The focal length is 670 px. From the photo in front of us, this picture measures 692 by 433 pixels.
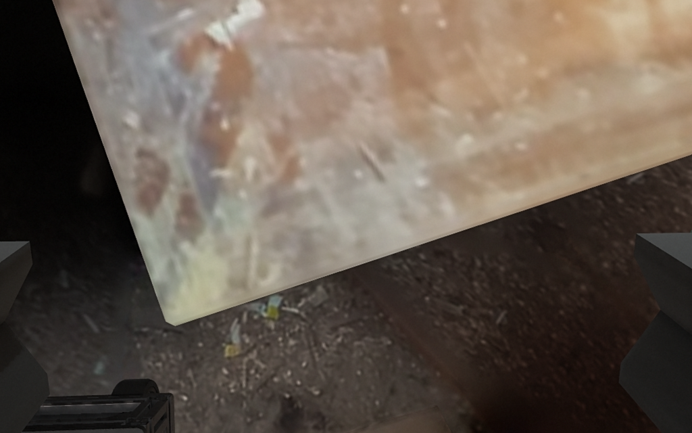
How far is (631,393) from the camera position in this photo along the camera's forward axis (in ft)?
0.286

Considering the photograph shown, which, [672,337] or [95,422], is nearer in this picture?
[672,337]

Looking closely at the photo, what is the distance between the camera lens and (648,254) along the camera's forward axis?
0.270ft

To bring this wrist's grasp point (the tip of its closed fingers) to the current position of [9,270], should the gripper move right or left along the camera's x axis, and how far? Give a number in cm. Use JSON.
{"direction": "left", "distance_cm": 3.8}

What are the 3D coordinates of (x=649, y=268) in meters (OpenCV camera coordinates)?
(0.038, 0.007, 0.083)

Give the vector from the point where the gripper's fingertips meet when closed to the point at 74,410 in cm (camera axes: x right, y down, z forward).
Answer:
(-31.8, 21.9, 68.3)

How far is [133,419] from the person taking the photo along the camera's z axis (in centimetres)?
72.2

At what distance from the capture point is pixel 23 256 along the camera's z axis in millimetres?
81

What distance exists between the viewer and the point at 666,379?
8.1 centimetres

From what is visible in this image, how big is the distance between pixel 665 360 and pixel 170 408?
79.7 cm

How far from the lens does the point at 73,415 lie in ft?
2.600

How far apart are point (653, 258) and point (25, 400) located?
0.078 metres

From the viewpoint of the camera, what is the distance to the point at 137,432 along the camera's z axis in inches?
27.18

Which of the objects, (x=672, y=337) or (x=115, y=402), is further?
(x=115, y=402)

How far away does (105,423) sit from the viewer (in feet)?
2.321

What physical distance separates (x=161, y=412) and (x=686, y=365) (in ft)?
2.481

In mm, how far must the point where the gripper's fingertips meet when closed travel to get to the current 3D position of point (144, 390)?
926

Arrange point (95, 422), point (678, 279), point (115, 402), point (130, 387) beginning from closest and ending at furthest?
point (678, 279), point (95, 422), point (115, 402), point (130, 387)

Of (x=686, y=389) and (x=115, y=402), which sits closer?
(x=686, y=389)

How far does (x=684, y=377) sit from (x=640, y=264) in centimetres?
1.5

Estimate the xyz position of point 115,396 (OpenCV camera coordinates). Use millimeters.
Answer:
(-281, 220, 815)

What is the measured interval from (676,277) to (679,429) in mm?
17

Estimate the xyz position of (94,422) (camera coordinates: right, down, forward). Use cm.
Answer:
(-27.1, 22.2, 71.8)

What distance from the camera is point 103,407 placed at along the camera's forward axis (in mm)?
784

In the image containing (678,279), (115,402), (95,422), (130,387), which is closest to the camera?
(678,279)

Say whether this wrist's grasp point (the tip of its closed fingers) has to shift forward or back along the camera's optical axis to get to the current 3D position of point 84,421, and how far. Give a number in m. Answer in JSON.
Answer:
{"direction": "forward", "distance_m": 0.618}
